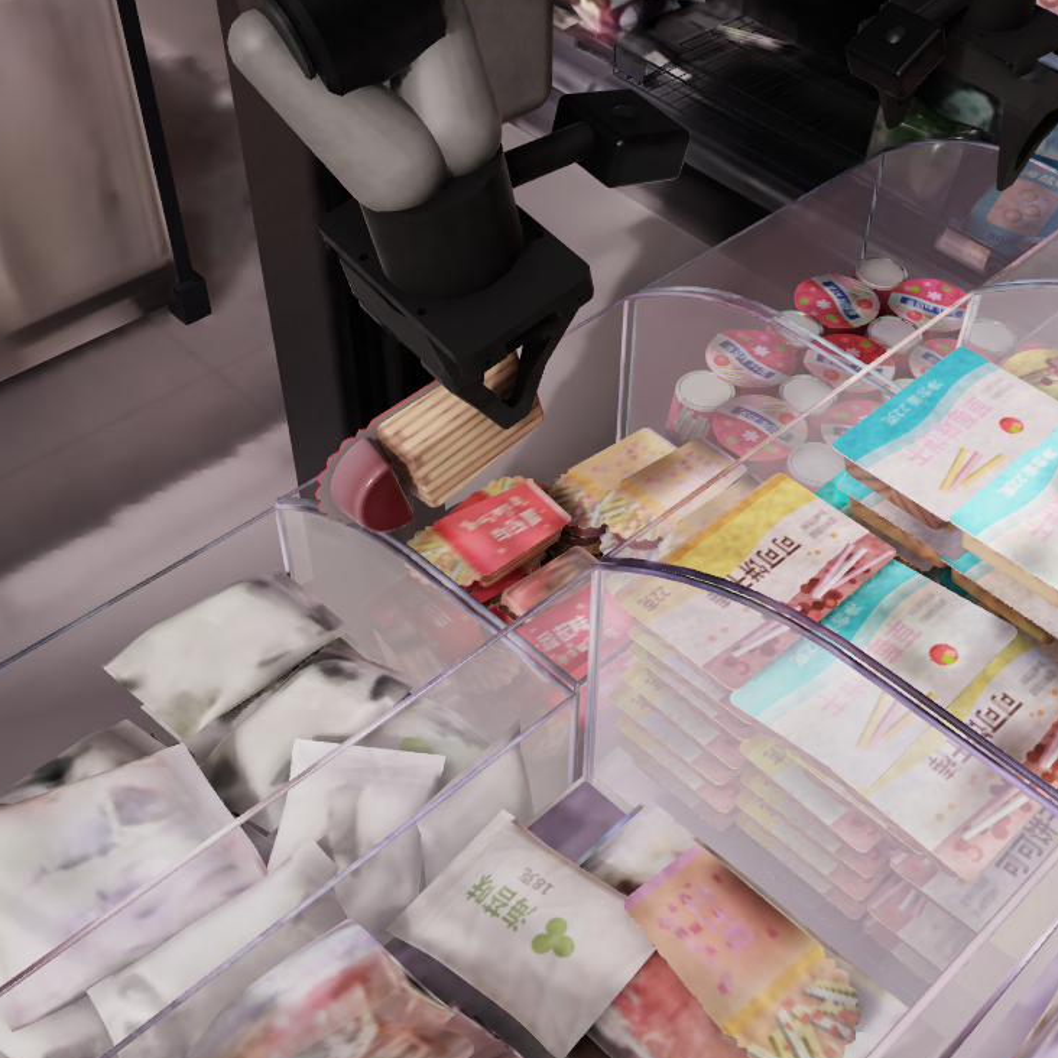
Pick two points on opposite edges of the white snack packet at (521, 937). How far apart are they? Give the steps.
True size ≈ 6.9 cm
Opposite edges: (481, 992), (576, 865)
Size in the image = sqrt((576 - 481)^2 + (992 - 865)^2) = 159 px
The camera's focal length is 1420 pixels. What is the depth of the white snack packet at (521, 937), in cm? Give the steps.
Depth = focal length * true size / size in the image = 1420 * 6.9 / 159 = 61.6 cm
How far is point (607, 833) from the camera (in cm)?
69.4
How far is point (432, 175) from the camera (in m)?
0.51
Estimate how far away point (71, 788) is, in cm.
69.2
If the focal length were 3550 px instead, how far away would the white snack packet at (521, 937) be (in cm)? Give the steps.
Depth = focal length * true size / size in the image = 3550 * 6.9 / 159 = 154.1 cm
